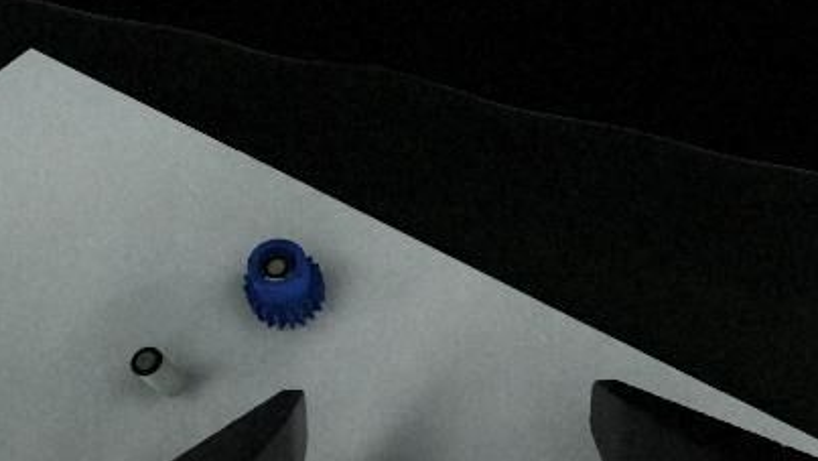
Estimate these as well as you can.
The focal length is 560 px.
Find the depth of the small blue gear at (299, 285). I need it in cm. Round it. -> 15 cm
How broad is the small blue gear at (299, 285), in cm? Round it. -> 2 cm
